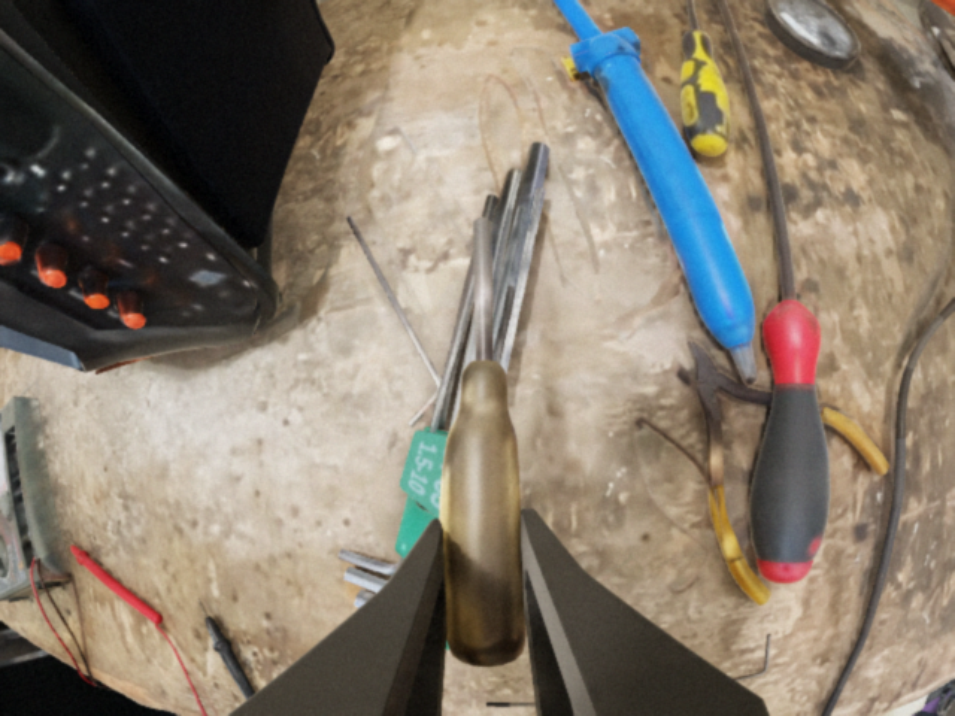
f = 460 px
left/right shift for the yellow handled side cutters at [715, 440]:
9.9cm right
left/right shift for the round shallow tin at [822, 36]:
23.4cm right
left/right shift for the blue solder sucker at [615, 78]:
6.8cm right
Up/down to aim the jaws at the blue solder sucker at [615, 78] (camera frame):
up
TCP to the blue solder sucker at [615, 78] along tool axis:
14.9cm
TCP to the yellow handled side cutters at [715, 440] along tool axis:
6.1cm
